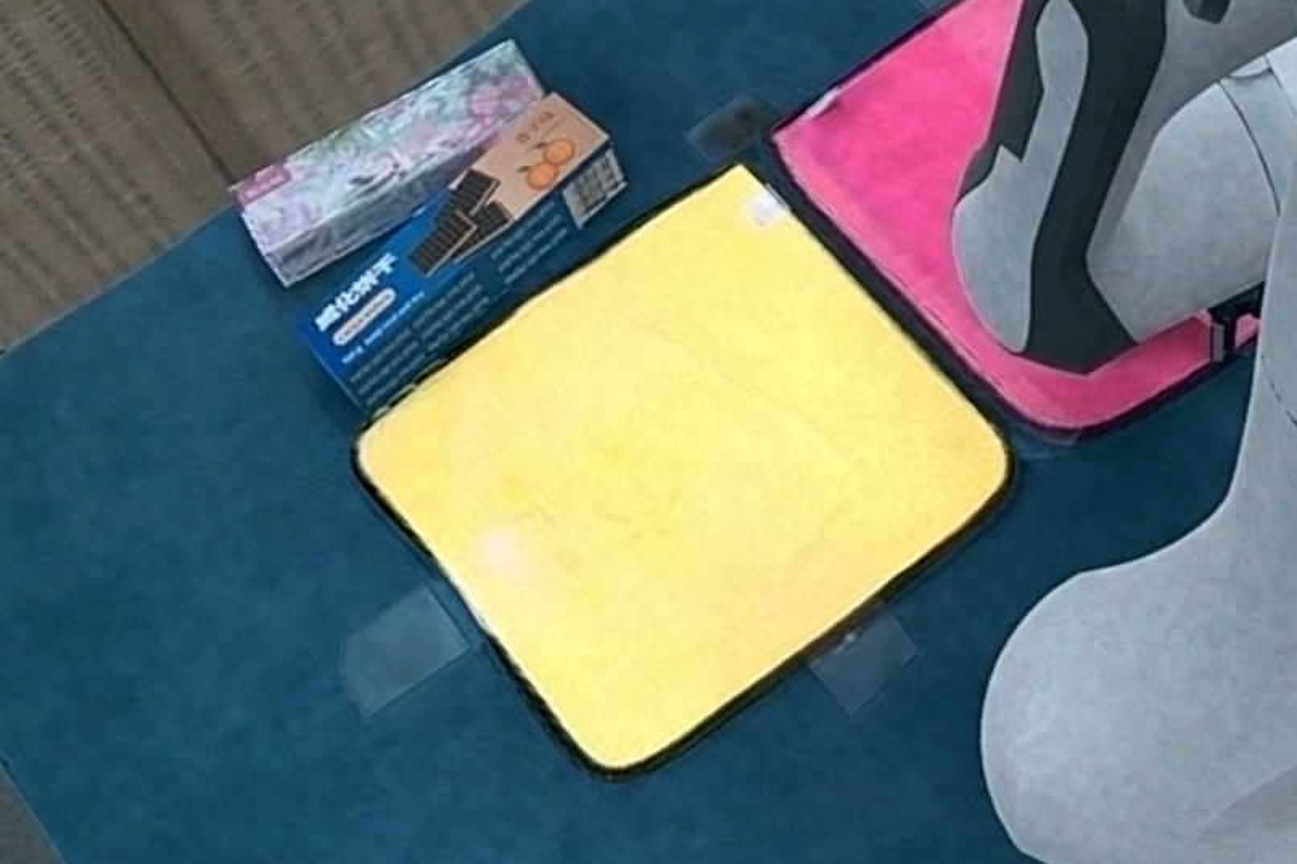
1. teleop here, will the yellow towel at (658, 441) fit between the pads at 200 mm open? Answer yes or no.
no
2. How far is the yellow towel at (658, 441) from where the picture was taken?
1129 mm
